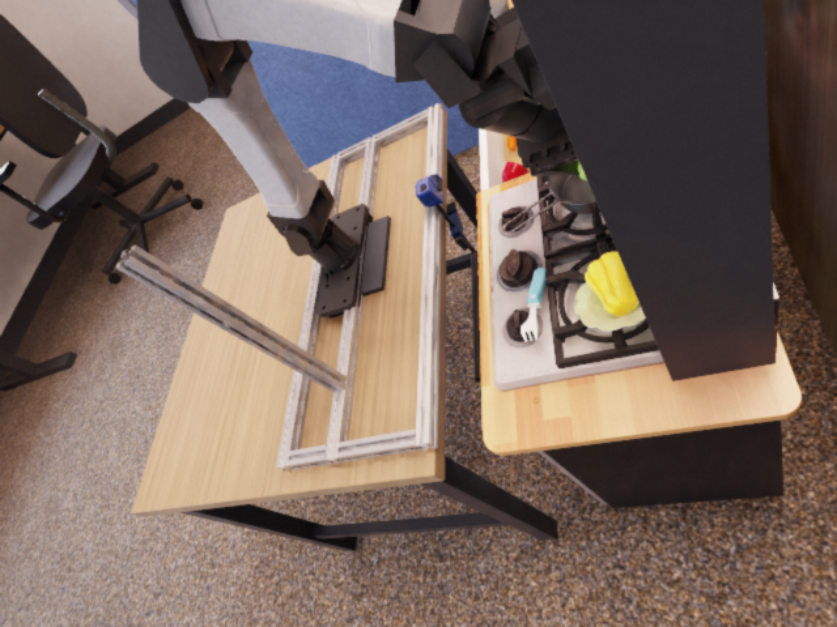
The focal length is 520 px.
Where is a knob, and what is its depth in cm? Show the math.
Location: (514, 269)
Edge pixels: (508, 286), (525, 252)
Apparent size = √((525 − 508)² + (286 − 252)²) = 38 px
Actual size ≈ 4.7 cm
Depth = focal length × actual size ÷ apparent size = 520 × 4.7 ÷ 38 = 64.3 cm
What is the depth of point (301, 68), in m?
1.410
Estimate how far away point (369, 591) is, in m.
1.122
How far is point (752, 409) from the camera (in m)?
0.443
